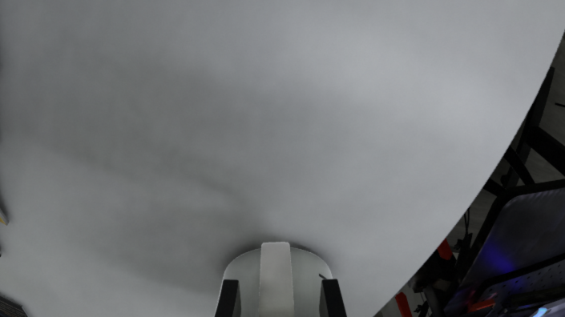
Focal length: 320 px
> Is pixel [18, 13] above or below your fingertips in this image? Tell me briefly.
Pixel [18, 13] appears above the fingertips in the image.
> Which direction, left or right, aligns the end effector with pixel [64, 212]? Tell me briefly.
To reach pixel [64, 212], the hand has to go left.
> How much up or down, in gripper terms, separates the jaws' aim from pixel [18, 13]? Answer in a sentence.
The TCP, moving up or down in the tool frame to center on pixel [18, 13], needs to go 14 cm up.
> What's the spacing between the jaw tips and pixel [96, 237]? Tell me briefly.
Pixel [96, 237] sits 15 cm from the gripper's fingertips.
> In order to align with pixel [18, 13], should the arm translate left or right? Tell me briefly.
To reach pixel [18, 13], the hand has to go left.
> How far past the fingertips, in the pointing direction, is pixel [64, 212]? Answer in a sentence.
The axial distance from the jaws to pixel [64, 212] is 5 cm.
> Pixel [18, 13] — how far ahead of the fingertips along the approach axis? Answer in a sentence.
Projected onto the approach axis, the distance from the fingertips to pixel [18, 13] comes to 2 cm.
